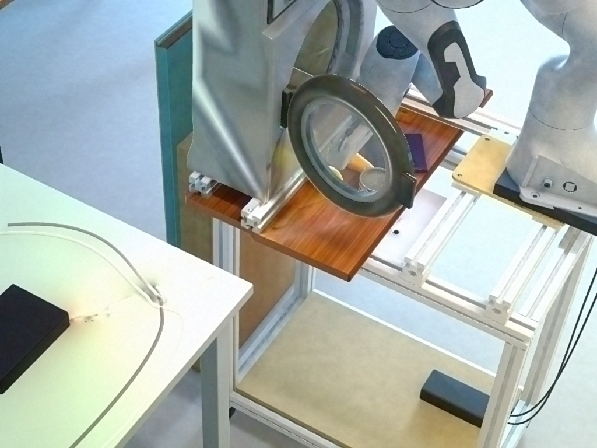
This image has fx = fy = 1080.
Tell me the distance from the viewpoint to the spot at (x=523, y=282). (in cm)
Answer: 179
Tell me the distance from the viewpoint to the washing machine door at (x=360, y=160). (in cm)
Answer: 173
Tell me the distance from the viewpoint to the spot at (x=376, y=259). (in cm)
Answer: 190
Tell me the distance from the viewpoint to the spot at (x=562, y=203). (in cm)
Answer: 186
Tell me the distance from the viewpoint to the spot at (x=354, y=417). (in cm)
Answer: 236
